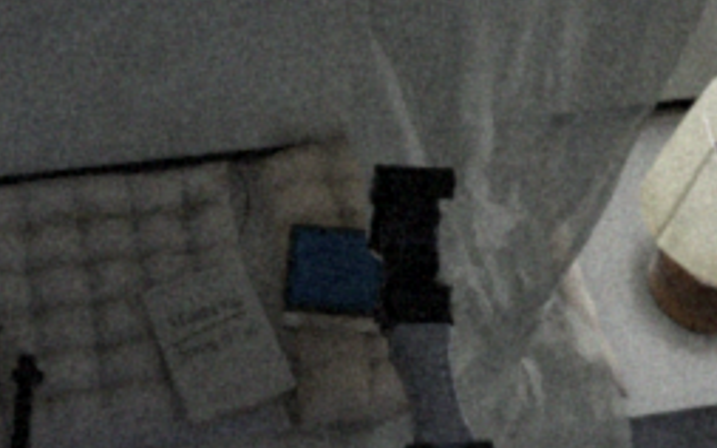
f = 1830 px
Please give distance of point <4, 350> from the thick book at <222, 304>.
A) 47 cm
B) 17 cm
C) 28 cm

C)

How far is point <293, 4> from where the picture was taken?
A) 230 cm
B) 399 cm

A)

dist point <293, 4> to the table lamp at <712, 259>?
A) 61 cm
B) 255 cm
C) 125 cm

A)

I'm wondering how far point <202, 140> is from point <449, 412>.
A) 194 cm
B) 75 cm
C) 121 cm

B)

